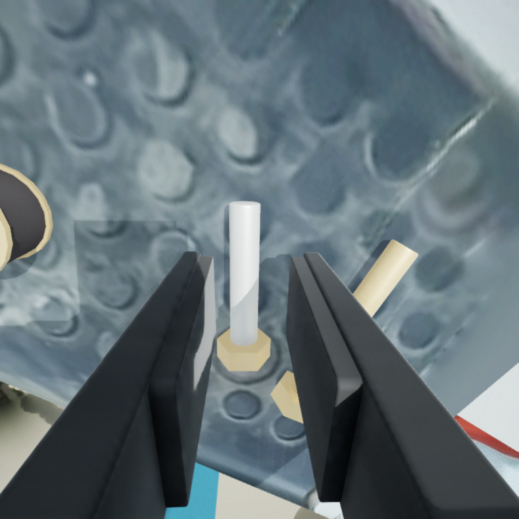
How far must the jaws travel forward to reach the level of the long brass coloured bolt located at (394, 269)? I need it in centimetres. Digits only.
0.5

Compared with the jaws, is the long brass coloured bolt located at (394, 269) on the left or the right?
right

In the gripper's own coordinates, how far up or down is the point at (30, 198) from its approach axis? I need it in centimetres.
2.3 up

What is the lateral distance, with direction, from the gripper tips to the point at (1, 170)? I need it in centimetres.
6.2 to the left

